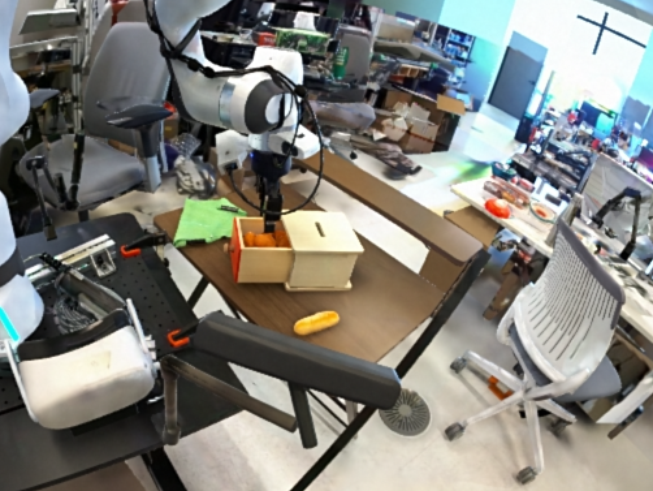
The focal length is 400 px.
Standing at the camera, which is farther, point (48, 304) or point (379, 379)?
point (48, 304)

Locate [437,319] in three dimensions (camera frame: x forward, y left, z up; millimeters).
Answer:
(949, -272, -177)

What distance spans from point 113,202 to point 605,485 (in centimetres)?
299.7

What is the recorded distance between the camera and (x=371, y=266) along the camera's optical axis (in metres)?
0.995

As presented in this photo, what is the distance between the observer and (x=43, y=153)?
4.672 feet

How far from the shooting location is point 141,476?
1.030 metres

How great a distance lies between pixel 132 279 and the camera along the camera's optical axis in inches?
28.76

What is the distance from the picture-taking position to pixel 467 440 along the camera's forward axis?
1.423m

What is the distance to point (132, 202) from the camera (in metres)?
2.191

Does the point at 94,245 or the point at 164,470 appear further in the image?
the point at 164,470

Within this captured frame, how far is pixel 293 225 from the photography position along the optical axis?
2.795ft

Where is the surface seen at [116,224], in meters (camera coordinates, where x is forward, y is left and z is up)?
(0.870, 0.497, 0.054)

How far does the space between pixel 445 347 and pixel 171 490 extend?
1.350 meters

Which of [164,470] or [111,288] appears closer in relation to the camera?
[111,288]

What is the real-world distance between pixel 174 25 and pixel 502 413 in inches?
70.98

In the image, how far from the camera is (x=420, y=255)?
2.412 m

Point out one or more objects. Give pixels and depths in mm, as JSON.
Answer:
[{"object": "green towel", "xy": [200, 223], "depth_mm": 958}, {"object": "light chair", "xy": [563, 358], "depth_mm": 1103}]

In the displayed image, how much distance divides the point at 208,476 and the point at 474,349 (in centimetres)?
135.2
